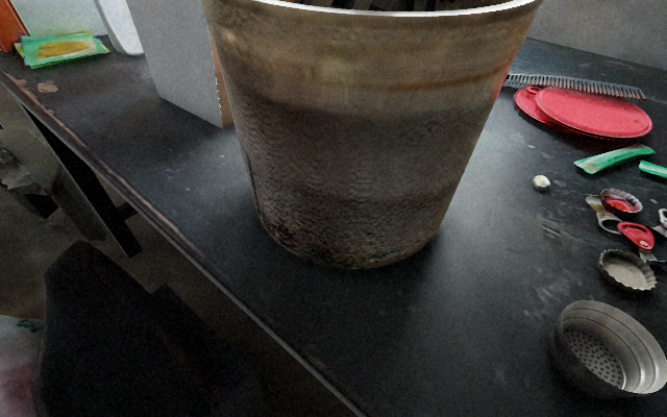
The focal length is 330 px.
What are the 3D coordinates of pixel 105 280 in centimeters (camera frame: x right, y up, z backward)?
(-42.8, -13.6, -61.6)

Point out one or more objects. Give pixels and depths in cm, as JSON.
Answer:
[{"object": "green plastic tube", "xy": [584, 165], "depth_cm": 26.3}, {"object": "round perforated metal cup", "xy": [626, 360], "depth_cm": 15.6}, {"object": "crown cap", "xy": [624, 201], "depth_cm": 23.9}, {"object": "weathered round container", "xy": [385, 171], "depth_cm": 13.4}, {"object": "green sachet", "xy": [74, 49], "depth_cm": 38.7}]

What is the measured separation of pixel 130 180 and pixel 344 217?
179 millimetres

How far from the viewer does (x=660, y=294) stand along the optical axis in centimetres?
18.7

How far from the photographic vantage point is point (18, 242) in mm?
1165

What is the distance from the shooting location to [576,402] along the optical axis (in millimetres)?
147

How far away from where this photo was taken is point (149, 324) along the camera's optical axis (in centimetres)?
56.7

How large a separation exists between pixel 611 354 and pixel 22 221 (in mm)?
1690

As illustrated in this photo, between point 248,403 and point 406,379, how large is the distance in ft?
2.275

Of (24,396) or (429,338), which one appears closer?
(429,338)

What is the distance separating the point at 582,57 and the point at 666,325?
0.404m

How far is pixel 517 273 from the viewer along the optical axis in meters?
0.194

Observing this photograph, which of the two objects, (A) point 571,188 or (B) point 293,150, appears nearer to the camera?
(B) point 293,150

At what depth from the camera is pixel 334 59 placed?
0.101 m

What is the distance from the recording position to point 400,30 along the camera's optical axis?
0.309ft

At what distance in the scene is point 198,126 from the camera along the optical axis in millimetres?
295

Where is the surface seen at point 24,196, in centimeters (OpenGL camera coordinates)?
(-109.4, 4.2, -116.1)

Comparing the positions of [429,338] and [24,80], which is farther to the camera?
[24,80]
